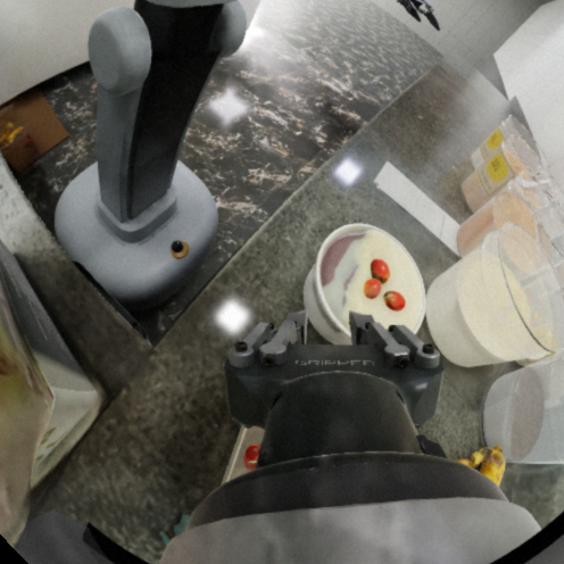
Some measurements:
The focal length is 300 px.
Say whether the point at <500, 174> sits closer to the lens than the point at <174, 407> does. no
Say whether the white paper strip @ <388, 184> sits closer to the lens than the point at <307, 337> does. no
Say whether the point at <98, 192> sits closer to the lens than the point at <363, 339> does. no
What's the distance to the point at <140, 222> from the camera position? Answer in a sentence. I'd estimate 829mm.
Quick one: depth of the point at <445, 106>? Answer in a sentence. It's about 776mm away.
